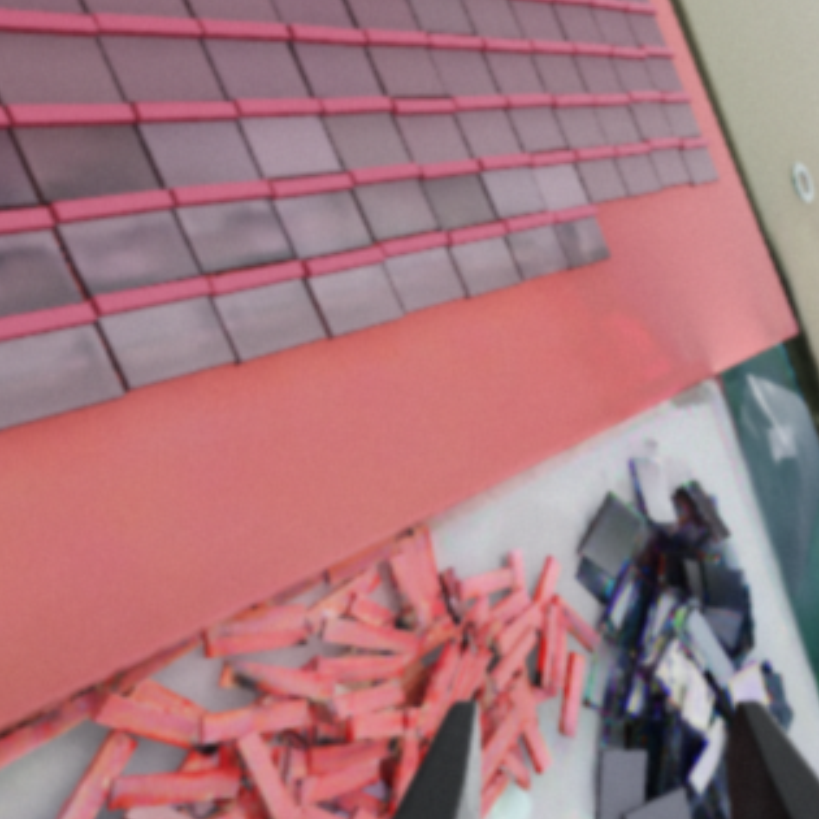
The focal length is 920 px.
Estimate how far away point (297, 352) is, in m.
0.252
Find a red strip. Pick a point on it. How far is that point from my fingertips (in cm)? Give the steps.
Where the fingertips would meet: at (605, 729), depth ≈ 12.2 cm
Red strip: at (139, 796), depth ≈ 21.0 cm
Ahead = object depth − fingertip depth = 21.0 − 12.2 = 8.8 cm
Right of the fingertips ≈ -10.1 cm
Down from the fingertips ≈ 4.1 cm
Total distance = √(ahead² + right² + down²) = √(8.8² + (-10.1)² + 4.1²) = 14.0 cm
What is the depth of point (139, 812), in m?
0.212
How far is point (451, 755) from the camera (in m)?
0.105
